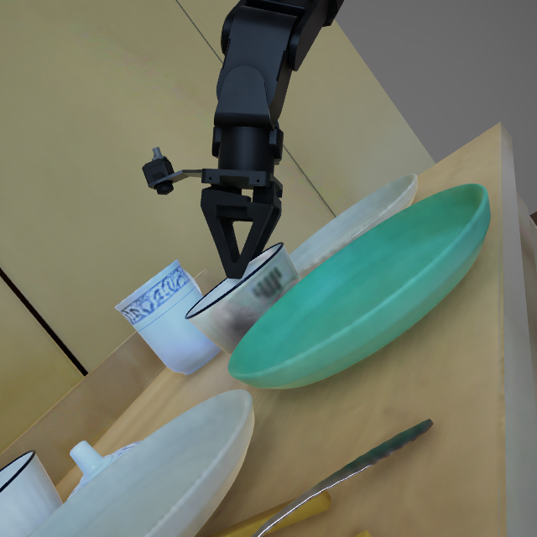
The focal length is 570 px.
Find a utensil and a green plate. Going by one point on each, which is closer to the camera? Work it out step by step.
Utensil: pixel (351, 467), depth ≈ 20.6 cm
Green plate: pixel (336, 310), depth ≈ 41.8 cm
Compare the depths: 20.6 < 41.8
Closer to the camera: utensil
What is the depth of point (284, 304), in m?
0.455
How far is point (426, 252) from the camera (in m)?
0.392
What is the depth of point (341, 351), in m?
0.287
